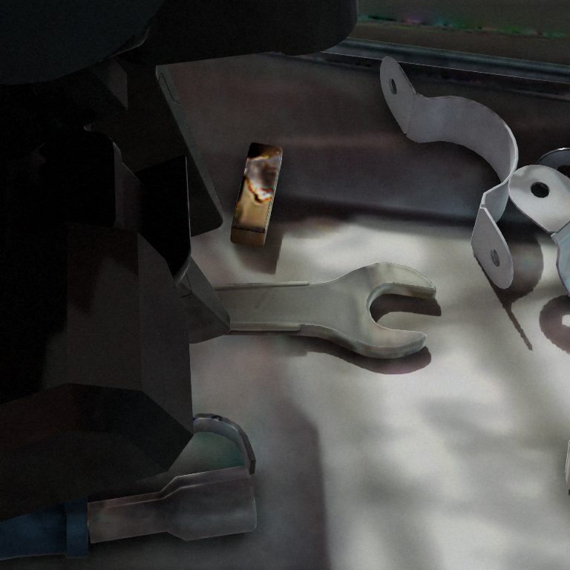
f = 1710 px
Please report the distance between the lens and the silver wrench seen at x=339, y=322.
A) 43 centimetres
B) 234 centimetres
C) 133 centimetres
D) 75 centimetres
A)
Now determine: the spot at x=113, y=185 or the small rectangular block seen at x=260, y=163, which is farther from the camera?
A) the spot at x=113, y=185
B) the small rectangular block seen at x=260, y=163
B)
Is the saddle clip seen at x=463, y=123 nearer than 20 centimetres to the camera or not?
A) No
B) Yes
A)
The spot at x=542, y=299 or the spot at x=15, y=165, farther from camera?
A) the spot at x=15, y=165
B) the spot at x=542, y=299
B)
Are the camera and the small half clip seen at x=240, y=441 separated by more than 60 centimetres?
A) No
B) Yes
A)
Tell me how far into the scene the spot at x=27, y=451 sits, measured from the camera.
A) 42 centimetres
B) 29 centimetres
B)
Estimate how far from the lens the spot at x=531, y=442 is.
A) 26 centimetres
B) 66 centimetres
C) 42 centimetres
C)
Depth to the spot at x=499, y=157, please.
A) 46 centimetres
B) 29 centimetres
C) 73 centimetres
A)
